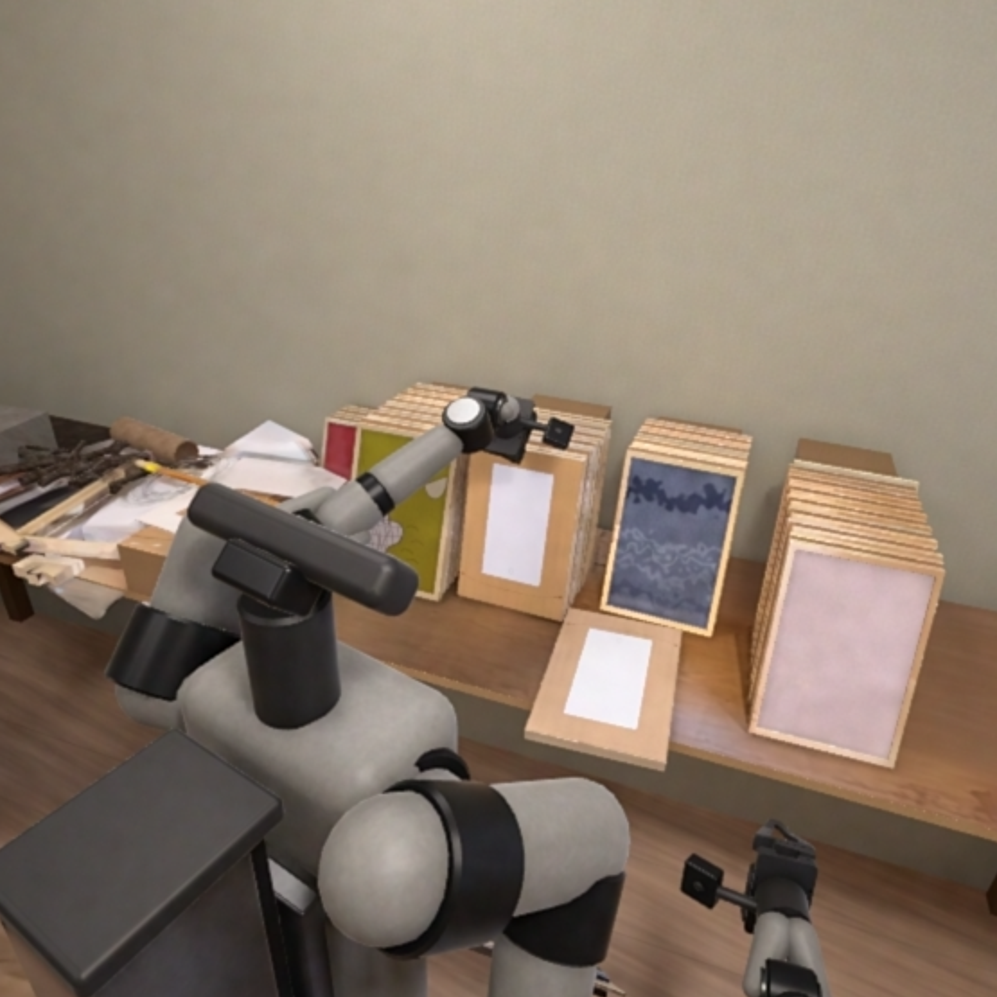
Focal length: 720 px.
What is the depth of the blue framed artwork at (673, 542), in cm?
127.4
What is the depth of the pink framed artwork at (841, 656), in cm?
110.3
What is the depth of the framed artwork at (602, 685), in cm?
112.9
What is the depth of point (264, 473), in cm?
154.2
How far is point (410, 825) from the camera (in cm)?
40.7
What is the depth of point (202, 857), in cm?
40.6
